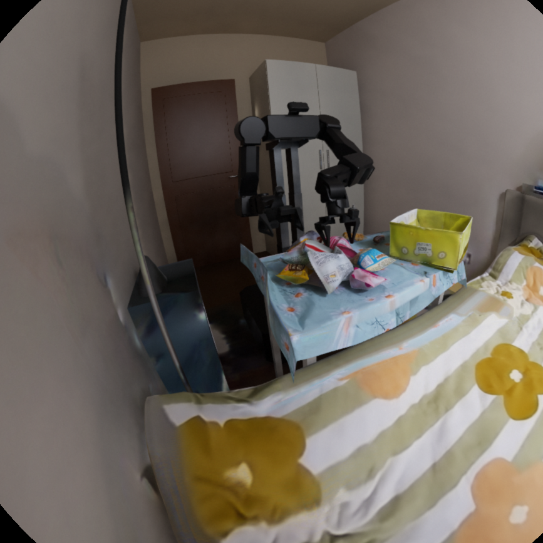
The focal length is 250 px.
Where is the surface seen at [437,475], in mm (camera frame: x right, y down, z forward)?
(316, 399, 297)

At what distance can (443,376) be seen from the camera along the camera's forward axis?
514 mm

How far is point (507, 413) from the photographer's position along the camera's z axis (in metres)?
0.342

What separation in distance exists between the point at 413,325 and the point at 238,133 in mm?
1005

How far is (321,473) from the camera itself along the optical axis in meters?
0.336

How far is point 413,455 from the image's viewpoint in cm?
35.7

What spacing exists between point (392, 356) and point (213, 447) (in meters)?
0.472

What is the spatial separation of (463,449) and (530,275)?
3.166 ft

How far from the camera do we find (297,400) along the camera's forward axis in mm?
486

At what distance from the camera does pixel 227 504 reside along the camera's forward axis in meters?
0.293

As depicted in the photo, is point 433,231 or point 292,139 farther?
point 292,139

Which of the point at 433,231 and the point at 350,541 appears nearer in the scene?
the point at 350,541

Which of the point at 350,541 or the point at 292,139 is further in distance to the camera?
the point at 292,139

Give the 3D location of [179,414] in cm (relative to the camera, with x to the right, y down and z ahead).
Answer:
(-19.0, 28.9, 43.1)

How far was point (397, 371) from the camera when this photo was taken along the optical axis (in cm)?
52.5

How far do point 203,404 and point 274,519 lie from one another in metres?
0.273

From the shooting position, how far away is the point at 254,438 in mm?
399
